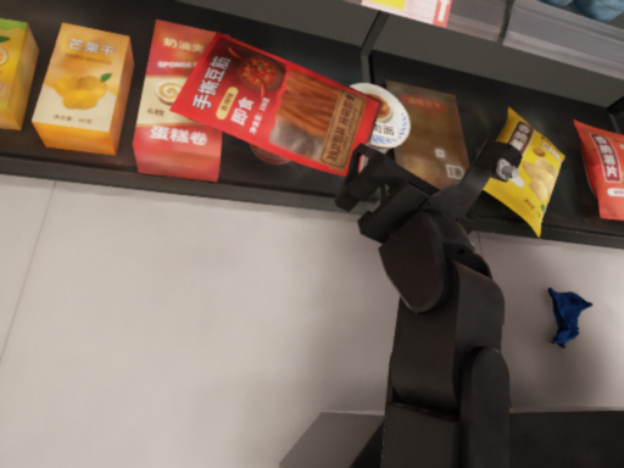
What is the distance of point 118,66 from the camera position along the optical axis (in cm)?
57.1

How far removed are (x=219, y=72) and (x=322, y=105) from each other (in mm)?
148

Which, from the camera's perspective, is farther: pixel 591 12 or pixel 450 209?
pixel 591 12

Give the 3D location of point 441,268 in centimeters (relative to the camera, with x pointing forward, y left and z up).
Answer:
(28.6, -9.6, -2.6)

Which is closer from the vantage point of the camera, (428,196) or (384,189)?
(428,196)

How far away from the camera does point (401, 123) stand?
1.990 ft

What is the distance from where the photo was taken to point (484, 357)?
259 mm

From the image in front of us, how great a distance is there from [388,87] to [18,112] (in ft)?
2.05

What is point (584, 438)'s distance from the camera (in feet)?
1.39

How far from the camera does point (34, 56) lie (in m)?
0.59

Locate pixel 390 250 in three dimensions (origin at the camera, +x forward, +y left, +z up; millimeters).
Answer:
(334, -68, -14)

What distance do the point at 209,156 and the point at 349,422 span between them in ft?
1.27

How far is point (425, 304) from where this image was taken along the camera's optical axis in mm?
283

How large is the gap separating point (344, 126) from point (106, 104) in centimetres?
33.6

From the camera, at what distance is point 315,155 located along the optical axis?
1.691 feet

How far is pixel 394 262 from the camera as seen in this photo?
32.5cm

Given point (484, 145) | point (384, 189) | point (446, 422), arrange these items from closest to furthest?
1. point (446, 422)
2. point (484, 145)
3. point (384, 189)

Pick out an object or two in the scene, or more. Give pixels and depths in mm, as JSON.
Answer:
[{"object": "orange snack box", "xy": [88, 90], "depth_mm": 541}, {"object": "blue cloth", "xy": [564, 307], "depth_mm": 802}]
